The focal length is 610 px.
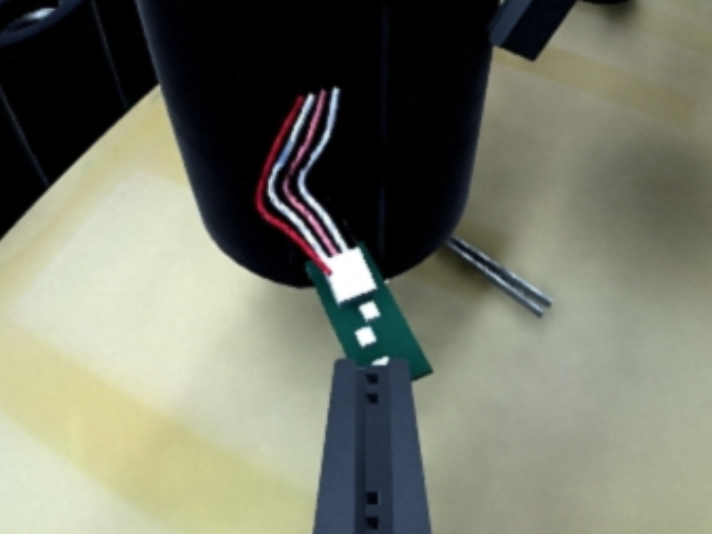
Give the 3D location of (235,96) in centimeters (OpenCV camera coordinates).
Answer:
(-2.4, -3.4, 11.7)

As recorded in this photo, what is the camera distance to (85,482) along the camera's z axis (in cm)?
22.9

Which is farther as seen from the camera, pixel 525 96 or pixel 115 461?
pixel 525 96

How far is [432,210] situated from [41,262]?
0.767ft

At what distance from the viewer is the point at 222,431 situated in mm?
245

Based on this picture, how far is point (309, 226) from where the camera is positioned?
0.513 ft

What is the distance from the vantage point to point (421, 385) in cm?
25.7

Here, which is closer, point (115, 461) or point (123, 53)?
point (115, 461)

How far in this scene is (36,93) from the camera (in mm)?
319

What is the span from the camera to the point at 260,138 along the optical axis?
125 millimetres

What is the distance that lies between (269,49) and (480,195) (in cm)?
22.4

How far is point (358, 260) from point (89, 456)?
7.14 inches

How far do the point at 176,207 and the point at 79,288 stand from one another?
0.222 ft

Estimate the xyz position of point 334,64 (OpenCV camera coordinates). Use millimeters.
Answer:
(-4, -40, 115)

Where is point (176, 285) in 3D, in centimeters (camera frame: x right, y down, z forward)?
(-8.7, 0.9, 28.7)

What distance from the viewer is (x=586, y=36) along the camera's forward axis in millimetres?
414

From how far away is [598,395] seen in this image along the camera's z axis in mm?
251

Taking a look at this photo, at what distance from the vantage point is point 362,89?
0.121 metres

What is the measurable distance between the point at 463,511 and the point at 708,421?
12.3 centimetres

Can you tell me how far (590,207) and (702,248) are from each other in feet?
0.225
